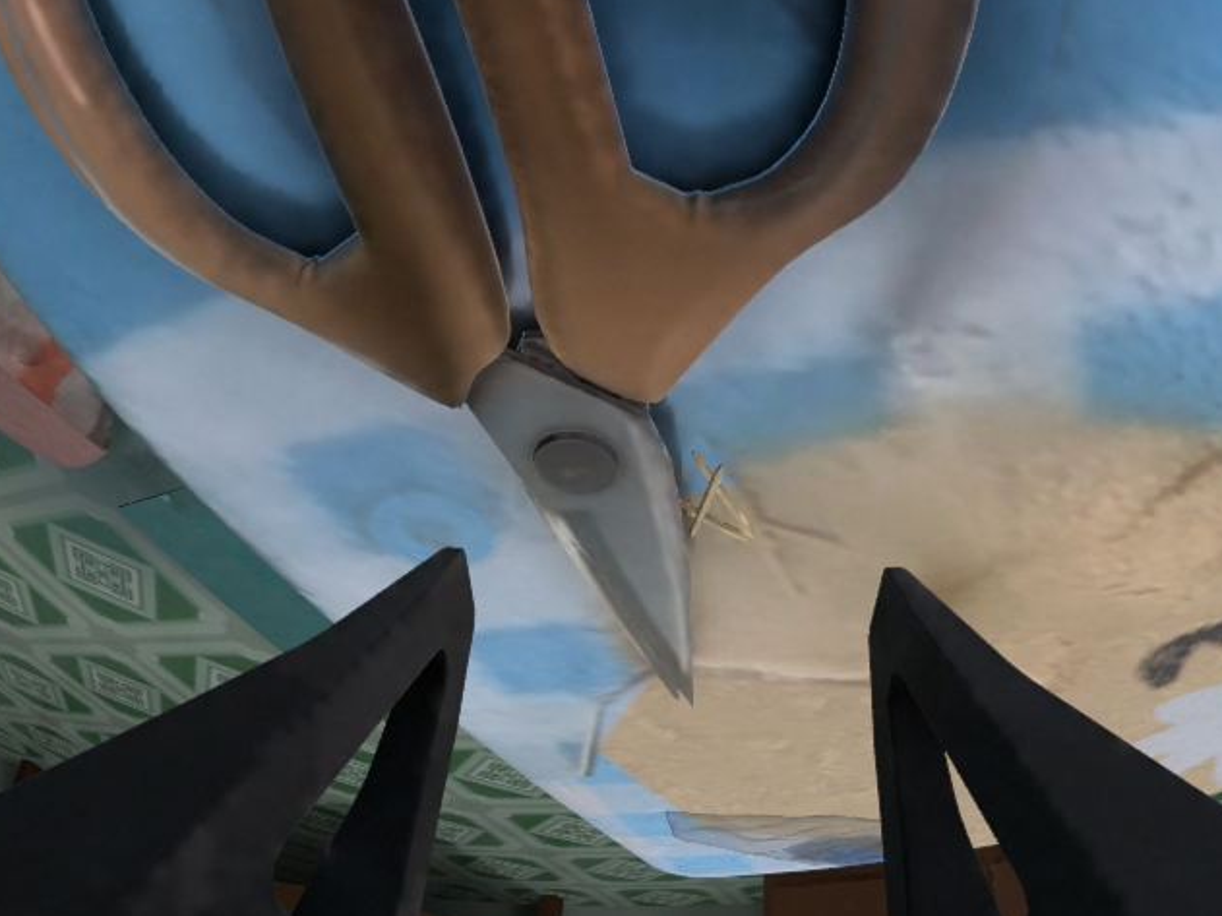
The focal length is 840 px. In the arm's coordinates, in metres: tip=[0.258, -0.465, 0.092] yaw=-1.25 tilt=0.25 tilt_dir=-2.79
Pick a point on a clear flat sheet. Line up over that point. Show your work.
Clear flat sheet: pixel (742, 833)
Where the gripper would land: (680, 423)
Gap right in the image ≈ 0.027 m
Gap up in the image ≈ -0.208 m
Image right, in the arm's axes = (cos(yaw), sin(yaw)) = (cos(-1.25), sin(-1.25)) = (0.315, -0.949)
Image up, in the arm's axes = (-sin(yaw), cos(yaw)) = (0.949, 0.315)
Move = gap right * image right + gap up * image up = 0.027 * (0.315, -0.949) + (-0.208) * (0.949, 0.315) = (-0.189, -0.091) m
Target = tip + move = (0.258, -0.465) + (-0.189, -0.091) = (0.069, -0.556) m
Length of the move = sqrt((-0.189)^2 + (-0.091)^2) = 0.210 m
Lined up before moving (within 0.02 m)? 0.210 >= 0.02, so no
